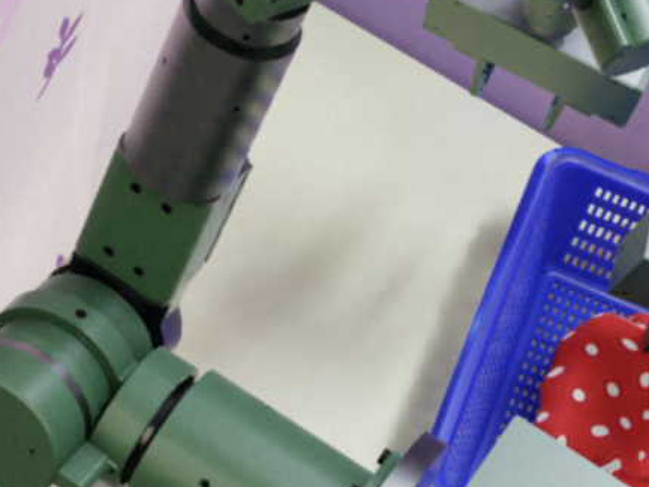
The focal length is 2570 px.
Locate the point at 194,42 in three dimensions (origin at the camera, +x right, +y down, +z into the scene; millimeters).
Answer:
(-68, -105, 1344)

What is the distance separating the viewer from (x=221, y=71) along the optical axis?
134.5 centimetres

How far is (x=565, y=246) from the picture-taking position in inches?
79.35

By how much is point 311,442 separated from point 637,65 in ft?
1.02

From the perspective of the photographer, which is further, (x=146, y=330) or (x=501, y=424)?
(x=501, y=424)

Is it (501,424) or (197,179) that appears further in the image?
(501,424)

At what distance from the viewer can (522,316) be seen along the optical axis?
1994 millimetres

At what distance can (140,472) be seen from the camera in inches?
56.50

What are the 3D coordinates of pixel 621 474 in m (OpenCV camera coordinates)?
(0.217, 0.169, 1.873)

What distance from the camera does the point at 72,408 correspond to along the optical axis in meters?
1.43

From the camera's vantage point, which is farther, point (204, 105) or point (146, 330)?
point (146, 330)

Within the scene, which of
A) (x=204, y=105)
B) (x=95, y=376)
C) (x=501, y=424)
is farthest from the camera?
(x=501, y=424)

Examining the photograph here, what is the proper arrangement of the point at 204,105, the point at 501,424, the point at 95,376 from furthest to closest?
the point at 501,424
the point at 95,376
the point at 204,105

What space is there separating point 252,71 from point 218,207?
0.381 feet

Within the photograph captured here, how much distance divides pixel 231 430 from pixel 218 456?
0.055 ft

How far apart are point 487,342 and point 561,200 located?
18.3 cm

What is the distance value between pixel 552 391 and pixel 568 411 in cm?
2.5

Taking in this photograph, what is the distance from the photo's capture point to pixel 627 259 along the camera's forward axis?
1808 millimetres

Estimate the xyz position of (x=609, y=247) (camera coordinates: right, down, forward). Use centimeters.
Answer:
(22.3, 0.3, 200.5)

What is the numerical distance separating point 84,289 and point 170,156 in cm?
12.5

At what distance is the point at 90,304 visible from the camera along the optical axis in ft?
4.82

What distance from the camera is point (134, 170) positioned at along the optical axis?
1.41 m

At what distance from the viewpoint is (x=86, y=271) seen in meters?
1.50
